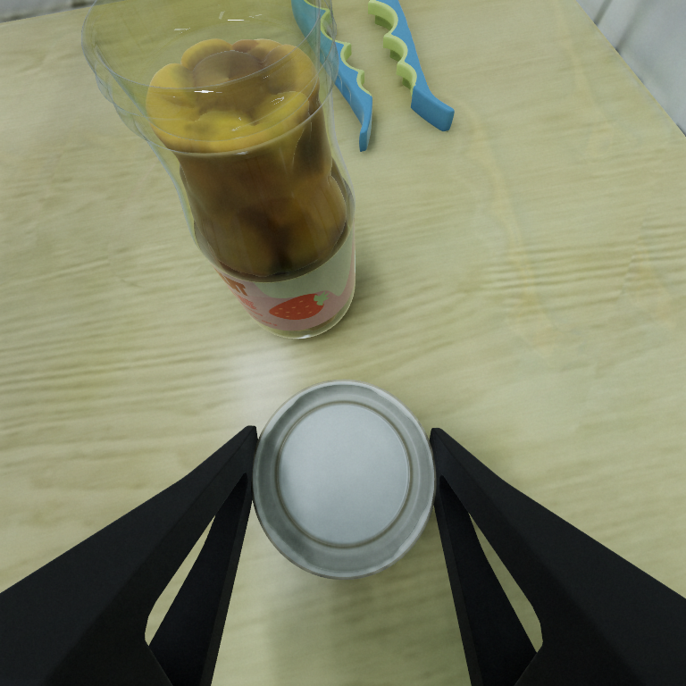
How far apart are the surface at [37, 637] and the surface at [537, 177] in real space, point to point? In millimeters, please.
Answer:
Approx. 274mm
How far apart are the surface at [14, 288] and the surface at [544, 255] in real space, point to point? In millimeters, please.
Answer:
Approx. 316mm
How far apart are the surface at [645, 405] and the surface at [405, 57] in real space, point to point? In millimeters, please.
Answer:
Approx. 264mm
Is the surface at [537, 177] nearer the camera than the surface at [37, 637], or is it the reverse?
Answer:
The surface at [37, 637]
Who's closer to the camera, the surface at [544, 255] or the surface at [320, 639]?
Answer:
The surface at [320, 639]
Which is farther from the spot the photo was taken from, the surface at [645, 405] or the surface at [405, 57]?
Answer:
The surface at [405, 57]
